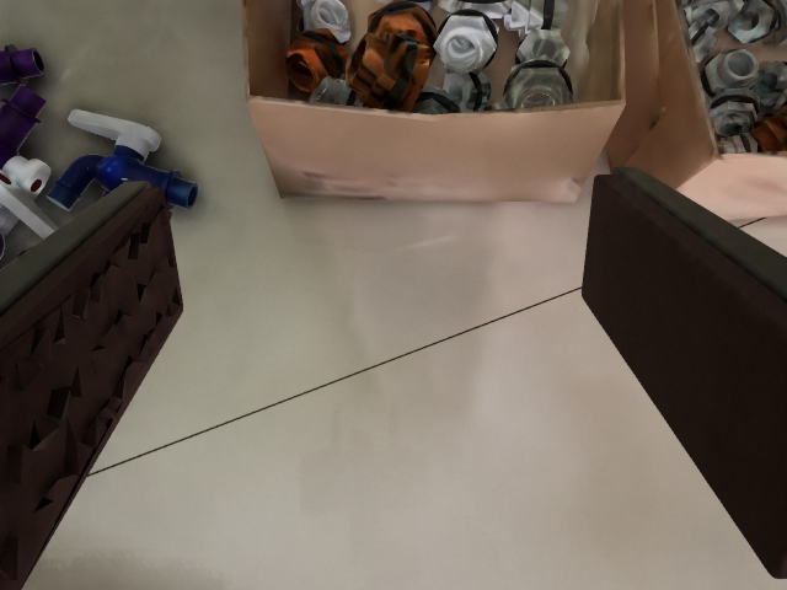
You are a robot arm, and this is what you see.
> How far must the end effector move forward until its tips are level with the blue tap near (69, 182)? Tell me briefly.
About 339 mm along the axis.
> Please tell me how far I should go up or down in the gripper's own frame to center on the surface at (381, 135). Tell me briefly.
Move the gripper 40 mm down.
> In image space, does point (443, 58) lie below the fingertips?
No.
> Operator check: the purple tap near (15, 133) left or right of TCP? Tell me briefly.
Looks like left.
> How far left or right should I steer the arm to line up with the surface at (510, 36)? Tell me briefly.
Probably 103 mm to the right.
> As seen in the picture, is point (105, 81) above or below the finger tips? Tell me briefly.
In the picture, point (105, 81) is above the finger tips.
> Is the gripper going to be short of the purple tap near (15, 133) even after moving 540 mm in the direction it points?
no
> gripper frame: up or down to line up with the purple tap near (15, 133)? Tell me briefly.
It's down.
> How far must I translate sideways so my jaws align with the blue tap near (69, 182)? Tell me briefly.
From here, 203 mm to the left.
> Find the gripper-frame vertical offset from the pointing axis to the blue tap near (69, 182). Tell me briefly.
You'd move 83 mm down.
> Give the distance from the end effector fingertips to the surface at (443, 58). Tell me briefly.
The gap is 377 mm.
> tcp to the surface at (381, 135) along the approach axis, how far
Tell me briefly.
About 275 mm along the axis.
